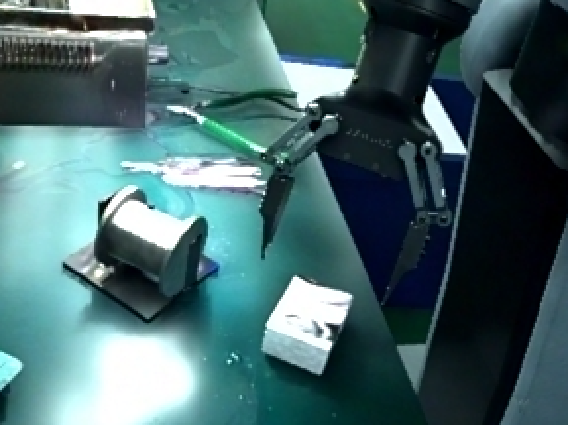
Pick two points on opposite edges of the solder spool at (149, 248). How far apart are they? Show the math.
True size ≈ 7.3 cm
Opposite edges: (114, 302), (171, 216)
Apparent size = √((171 − 114)² + (302 − 216)²) = 103 px
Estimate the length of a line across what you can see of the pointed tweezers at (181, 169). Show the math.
True size ≈ 12.2 cm
Opposite edges: (122, 169), (259, 169)
Apparent size = 259 − 122 = 137 px
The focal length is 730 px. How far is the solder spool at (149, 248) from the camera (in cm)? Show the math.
Depth = focal length × true size ÷ apparent size = 730 × 7.3 ÷ 103 = 51.7 cm
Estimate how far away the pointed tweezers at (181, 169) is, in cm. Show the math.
Depth = focal length × true size ÷ apparent size = 730 × 12.2 ÷ 137 = 65.0 cm
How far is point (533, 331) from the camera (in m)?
0.65
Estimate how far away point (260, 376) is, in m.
0.49
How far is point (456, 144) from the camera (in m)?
1.42
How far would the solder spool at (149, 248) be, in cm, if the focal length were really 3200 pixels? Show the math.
Depth = focal length × true size ÷ apparent size = 3200 × 7.3 ÷ 103 = 226.8 cm
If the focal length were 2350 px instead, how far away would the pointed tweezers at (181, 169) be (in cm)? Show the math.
Depth = focal length × true size ÷ apparent size = 2350 × 12.2 ÷ 137 = 209.3 cm
